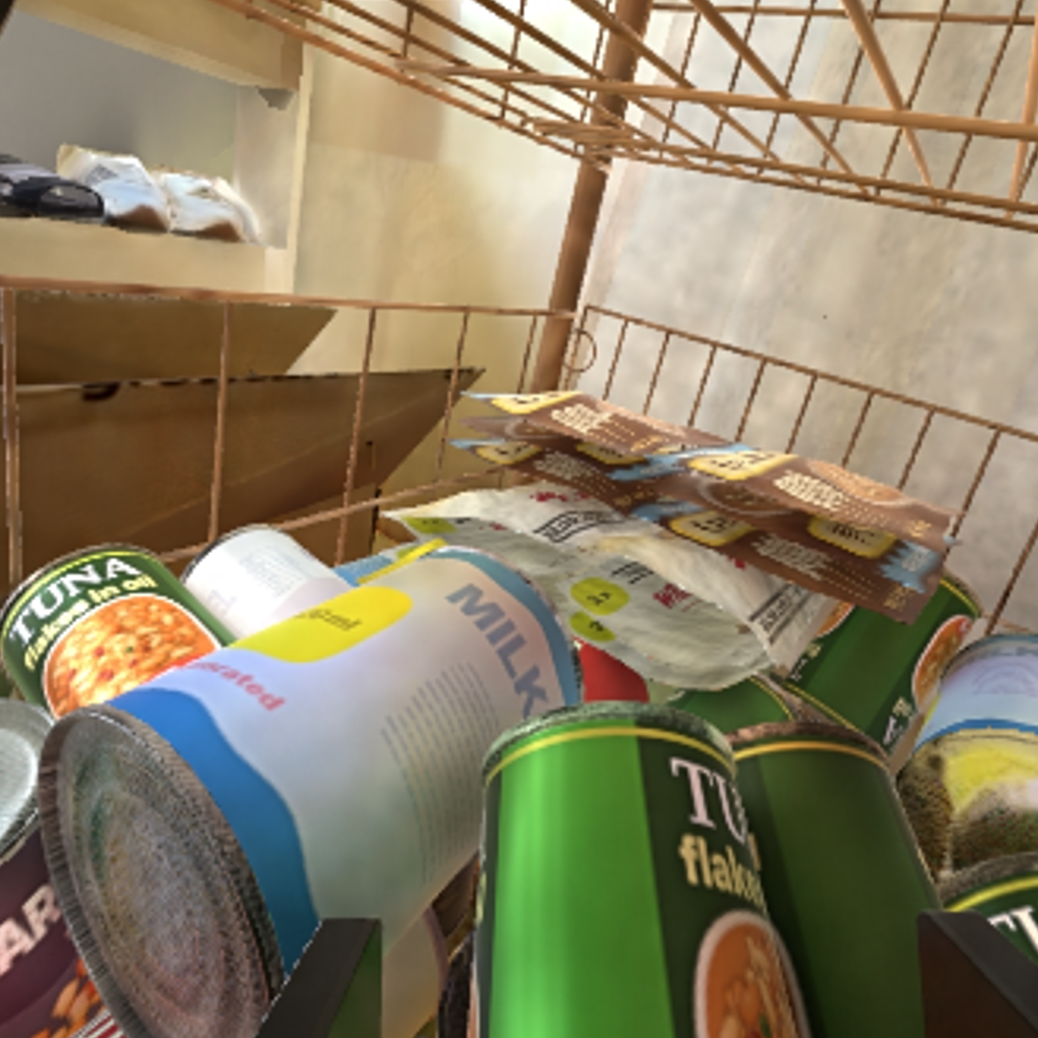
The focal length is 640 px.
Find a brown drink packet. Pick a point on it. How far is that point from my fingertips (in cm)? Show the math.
Where the fingertips would meet: at (645, 979), depth: about 8.0 cm
Brown drink packet: at (787, 522), depth: about 24.7 cm
Forward = object depth - fingertip depth = 24.7 - 8.0 = 16.7 cm
Right of the fingertips: about 8.0 cm
Down from the fingertips: about -3.6 cm
Total distance = sqrt(forward^2 + right^2 + down^2) = sqrt(16.7^2 + 8.0^2 + (-3.6)^2) = 18.9 cm
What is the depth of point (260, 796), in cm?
10.4
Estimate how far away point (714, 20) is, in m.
0.13
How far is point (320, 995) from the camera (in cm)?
6.2
